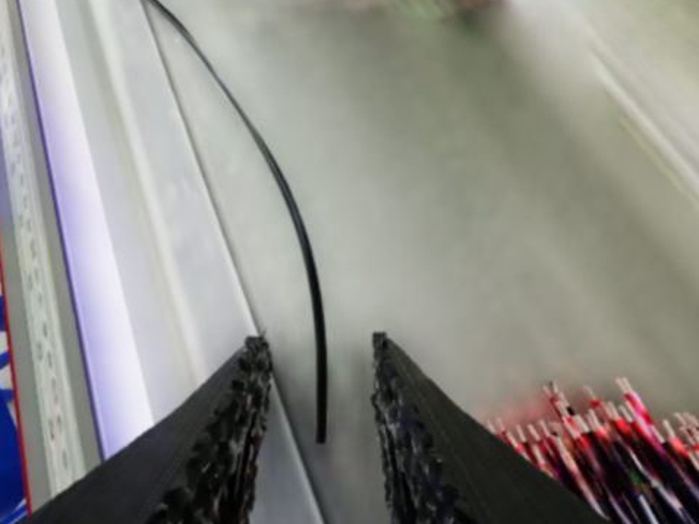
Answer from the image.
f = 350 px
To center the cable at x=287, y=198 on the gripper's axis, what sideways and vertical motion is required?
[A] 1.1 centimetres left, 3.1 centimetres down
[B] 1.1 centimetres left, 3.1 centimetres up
[B] 1.1 centimetres left, 3.1 centimetres up
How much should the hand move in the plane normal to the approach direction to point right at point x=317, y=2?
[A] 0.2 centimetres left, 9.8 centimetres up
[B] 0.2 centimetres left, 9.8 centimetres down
[A] 0.2 centimetres left, 9.8 centimetres up
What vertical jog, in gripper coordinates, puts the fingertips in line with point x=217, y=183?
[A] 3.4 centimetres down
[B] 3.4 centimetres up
[B] 3.4 centimetres up
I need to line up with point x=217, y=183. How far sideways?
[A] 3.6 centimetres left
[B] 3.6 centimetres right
[A] 3.6 centimetres left
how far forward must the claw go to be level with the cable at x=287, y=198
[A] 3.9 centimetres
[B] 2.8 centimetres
[A] 3.9 centimetres
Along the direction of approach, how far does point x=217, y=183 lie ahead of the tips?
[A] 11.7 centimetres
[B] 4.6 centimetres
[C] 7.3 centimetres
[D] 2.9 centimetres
[B] 4.6 centimetres
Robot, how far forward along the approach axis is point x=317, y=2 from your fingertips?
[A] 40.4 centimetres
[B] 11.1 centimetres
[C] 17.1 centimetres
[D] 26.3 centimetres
[B] 11.1 centimetres
